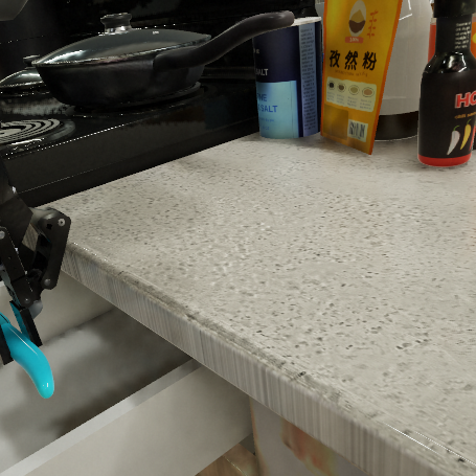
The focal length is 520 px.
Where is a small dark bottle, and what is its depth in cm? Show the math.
Location: (438, 127)
Edges: (446, 167), (453, 16)
Apparent size = sqrt((453 - 446)**2 + (167 - 16)**2) = 151 px
Physical size ~ 13.0 cm
Distance from the camera = focal length * physical size / apparent size = 520 * 13.0 / 151 = 44.8 cm
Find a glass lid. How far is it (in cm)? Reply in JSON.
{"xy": [133, 43], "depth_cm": 68.2}
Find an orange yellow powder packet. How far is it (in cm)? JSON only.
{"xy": [345, 121], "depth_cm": 59.4}
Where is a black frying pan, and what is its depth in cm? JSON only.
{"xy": [145, 73], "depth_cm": 67.7}
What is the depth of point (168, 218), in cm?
47.7
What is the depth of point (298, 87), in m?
0.64
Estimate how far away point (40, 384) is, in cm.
34.9
